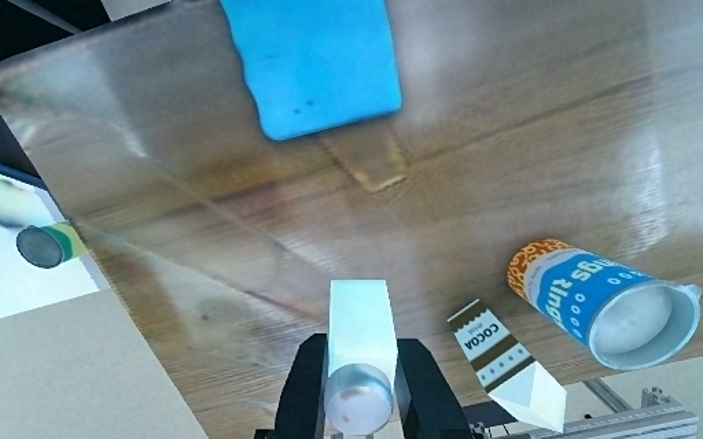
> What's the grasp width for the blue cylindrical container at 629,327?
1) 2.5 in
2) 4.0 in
1) 2.5 in
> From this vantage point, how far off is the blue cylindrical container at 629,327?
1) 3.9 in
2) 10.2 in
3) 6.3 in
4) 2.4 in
3) 6.3 in
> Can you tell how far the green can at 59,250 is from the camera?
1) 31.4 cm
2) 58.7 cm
1) 31.4 cm
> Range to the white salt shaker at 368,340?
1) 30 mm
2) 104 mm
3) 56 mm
2) 104 mm
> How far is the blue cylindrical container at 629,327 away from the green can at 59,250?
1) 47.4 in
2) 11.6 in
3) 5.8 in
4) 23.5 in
4) 23.5 in
